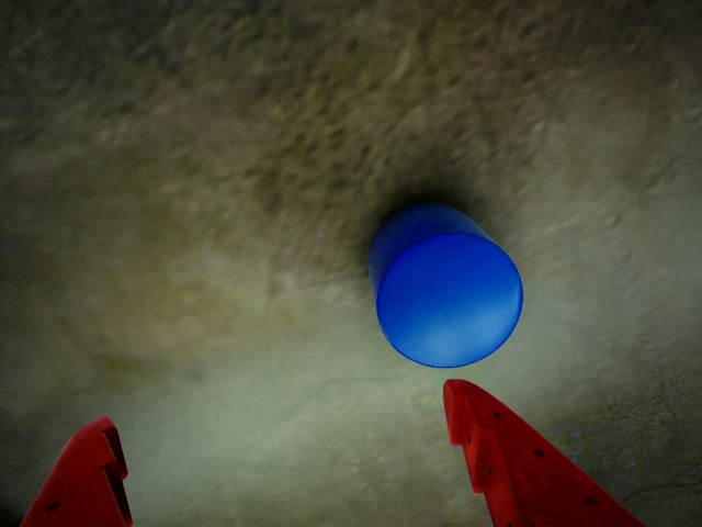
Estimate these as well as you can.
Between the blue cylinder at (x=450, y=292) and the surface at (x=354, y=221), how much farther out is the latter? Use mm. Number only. 29
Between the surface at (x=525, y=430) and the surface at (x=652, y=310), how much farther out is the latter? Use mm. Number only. 89
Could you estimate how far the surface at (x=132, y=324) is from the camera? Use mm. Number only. 168
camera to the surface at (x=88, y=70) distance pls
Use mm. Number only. 143
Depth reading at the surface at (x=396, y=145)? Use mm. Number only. 152
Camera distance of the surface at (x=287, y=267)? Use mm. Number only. 163
